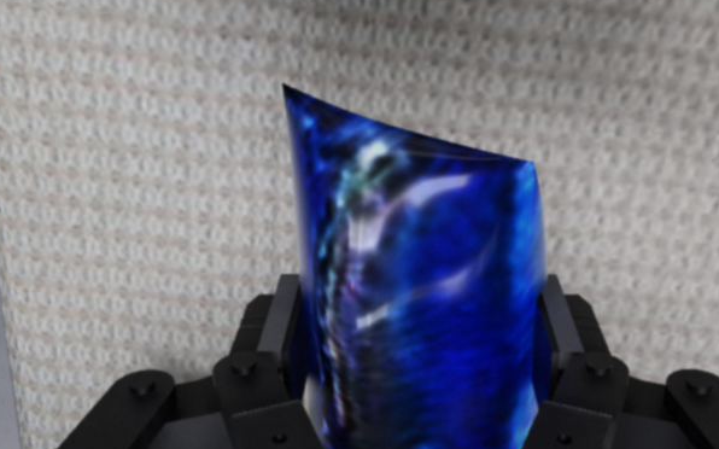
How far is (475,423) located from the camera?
7.86 inches

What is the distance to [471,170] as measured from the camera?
0.176 meters

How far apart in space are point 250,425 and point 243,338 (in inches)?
1.78

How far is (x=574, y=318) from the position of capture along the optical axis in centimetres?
19.6

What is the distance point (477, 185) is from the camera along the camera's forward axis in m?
0.176

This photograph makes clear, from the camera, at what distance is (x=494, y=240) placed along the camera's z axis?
180 millimetres

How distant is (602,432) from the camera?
14.3 centimetres

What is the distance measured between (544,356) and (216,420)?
0.070 meters

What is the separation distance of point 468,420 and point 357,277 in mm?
49

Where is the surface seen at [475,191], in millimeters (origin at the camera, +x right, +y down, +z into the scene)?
(24, -7, 176)

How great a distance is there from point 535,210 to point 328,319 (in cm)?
5.0

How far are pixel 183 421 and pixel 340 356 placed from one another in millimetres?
35

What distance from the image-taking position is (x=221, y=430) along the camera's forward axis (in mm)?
171

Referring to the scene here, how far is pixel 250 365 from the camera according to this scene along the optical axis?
0.562ft

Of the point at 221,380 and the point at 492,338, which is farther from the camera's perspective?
the point at 492,338

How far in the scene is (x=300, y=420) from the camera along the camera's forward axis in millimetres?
149

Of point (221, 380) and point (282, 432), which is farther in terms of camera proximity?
point (221, 380)

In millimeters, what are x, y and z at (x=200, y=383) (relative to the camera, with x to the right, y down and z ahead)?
(-32, 32, 178)

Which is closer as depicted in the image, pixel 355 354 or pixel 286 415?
pixel 286 415

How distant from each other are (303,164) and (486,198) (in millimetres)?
39

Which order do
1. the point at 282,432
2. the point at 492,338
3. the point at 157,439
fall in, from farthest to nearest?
the point at 492,338
the point at 157,439
the point at 282,432

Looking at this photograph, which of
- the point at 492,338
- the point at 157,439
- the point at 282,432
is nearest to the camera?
the point at 282,432

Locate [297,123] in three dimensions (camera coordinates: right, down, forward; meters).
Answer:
(-0.013, -0.021, 0.184)
